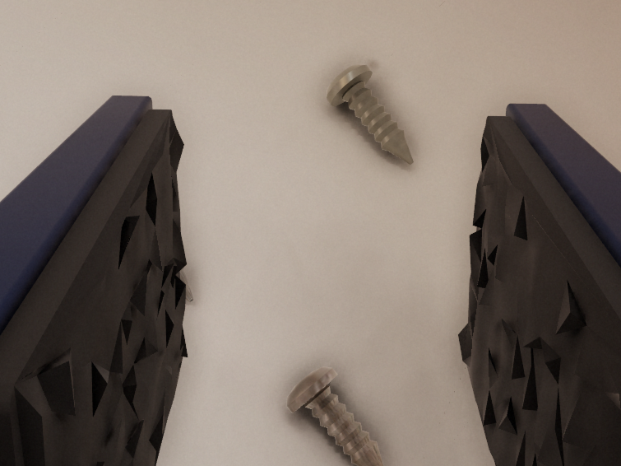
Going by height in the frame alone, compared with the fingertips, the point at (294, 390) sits lower.
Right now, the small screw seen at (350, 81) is 1.5 in from the gripper tips.
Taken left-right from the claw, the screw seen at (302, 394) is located 0.1 in to the left.
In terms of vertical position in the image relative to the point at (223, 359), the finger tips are further up.
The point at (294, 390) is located 1.0 in from the end effector's fingertips.
